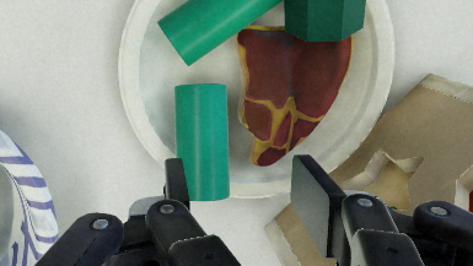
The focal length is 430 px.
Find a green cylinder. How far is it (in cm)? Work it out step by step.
Pixel: (200, 112)
Edge pixels: (200, 83), (203, 200)
Size in the image = √((203 − 200)² + (200 − 83)²) = 117 px
Physical size ≈ 6.0 cm
Depth = focal length × physical size ÷ size in the image = 430 × 6.0 ÷ 117 = 22.1 cm
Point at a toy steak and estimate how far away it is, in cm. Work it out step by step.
Pixel: (305, 93)
Edge pixels: (239, 96), (336, 96)
Size in the image = 336 − 239 = 97 px
Physical size ≈ 5.4 cm
Depth = focal length × physical size ÷ size in the image = 430 × 5.4 ÷ 97 = 23.9 cm
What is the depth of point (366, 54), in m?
0.238
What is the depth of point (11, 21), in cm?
22.9
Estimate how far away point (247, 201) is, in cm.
26.7
